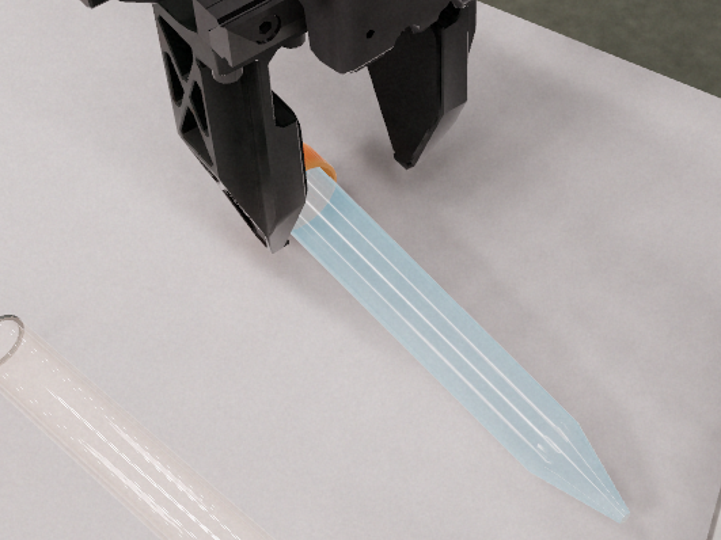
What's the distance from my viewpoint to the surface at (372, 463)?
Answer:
Depth: 11.7 inches.
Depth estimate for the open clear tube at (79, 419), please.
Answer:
The open clear tube at (79, 419) sits about 11.4 inches away.
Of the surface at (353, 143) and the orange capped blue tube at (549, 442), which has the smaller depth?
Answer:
Closer: the orange capped blue tube at (549, 442)
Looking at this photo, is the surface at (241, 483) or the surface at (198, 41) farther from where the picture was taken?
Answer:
The surface at (241, 483) lies farther out.
